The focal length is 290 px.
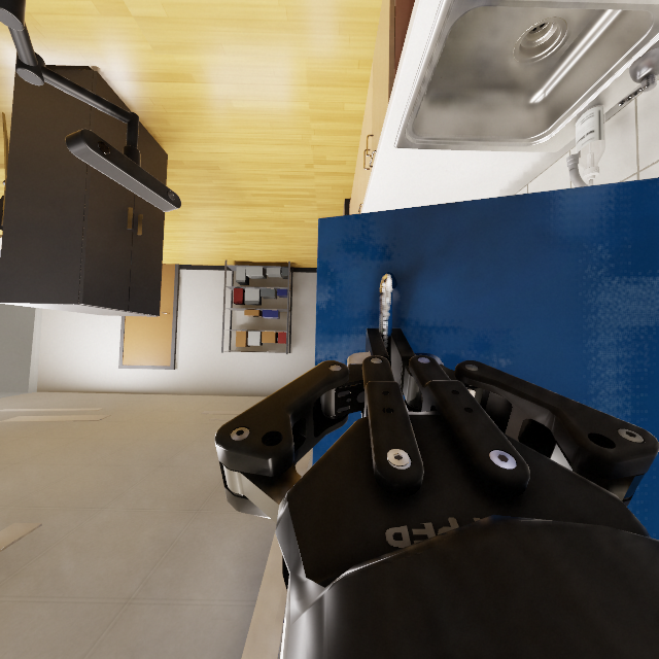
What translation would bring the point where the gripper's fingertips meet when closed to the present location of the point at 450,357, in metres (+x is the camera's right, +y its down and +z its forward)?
(0.042, 0.009, 0.004)

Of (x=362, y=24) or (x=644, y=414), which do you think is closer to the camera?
(x=644, y=414)

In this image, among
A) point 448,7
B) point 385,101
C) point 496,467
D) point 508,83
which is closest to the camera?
point 496,467

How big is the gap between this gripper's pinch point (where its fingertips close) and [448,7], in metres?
0.766

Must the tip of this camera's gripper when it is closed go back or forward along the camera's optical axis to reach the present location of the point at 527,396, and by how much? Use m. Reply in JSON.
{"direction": "back", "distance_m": 0.070}

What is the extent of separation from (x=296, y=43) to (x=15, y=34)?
157.9 centimetres

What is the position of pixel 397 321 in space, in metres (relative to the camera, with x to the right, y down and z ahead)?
(0.044, -0.005, 0.185)

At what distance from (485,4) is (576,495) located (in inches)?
34.02

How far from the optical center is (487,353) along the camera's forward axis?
16.7 cm

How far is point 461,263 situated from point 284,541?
16.8cm

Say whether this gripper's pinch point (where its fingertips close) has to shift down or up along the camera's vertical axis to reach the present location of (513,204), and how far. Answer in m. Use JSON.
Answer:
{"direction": "up", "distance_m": 0.082}

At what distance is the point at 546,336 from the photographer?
15.9 centimetres

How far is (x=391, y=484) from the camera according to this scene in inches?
2.60

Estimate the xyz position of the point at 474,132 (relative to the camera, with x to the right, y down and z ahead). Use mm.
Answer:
(461, -629, 912)

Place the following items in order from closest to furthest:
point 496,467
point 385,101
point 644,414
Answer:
point 496,467 → point 644,414 → point 385,101

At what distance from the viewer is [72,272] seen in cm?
153.1

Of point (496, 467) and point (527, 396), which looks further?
point (527, 396)

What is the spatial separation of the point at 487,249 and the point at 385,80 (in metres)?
1.271

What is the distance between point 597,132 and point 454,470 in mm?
1119

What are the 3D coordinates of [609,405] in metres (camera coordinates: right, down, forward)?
(0.145, 0.039, 0.148)

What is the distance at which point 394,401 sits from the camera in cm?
9.1

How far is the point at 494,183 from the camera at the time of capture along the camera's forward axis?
115.9 centimetres

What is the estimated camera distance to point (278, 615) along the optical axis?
3.740 ft

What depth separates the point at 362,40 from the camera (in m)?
1.440

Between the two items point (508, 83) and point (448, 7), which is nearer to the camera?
point (448, 7)

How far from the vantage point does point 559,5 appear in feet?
1.819

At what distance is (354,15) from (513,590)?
197.9 cm
